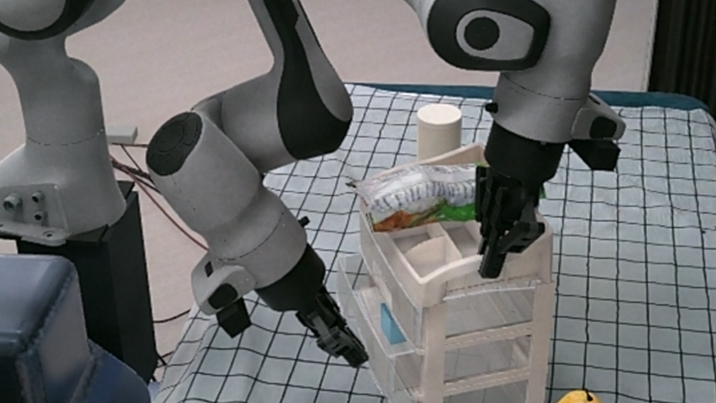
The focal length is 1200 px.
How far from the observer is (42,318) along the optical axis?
1520 millimetres

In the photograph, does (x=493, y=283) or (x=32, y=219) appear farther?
(x=32, y=219)

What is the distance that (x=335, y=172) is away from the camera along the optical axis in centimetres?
185.1

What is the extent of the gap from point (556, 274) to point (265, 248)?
0.569 m

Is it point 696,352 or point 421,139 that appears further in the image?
point 421,139

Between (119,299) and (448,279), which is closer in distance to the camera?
(448,279)

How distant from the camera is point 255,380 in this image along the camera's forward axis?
1435 millimetres

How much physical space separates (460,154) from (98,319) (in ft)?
2.184

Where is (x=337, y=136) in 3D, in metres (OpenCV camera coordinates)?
(-0.021, -0.064, 1.187)

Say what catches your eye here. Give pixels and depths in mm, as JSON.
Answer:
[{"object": "snack bag", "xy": [425, 186], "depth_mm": 1272}]

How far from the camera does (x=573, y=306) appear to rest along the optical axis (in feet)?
5.111

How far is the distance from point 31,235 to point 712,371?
93.5 cm

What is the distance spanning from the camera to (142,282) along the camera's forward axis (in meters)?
1.880

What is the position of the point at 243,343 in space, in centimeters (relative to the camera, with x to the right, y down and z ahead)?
(-14.1, 17.5, 148.8)

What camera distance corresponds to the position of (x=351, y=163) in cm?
188.8

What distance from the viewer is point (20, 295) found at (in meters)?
1.545

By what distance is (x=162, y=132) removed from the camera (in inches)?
45.54

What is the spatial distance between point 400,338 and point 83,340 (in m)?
0.518
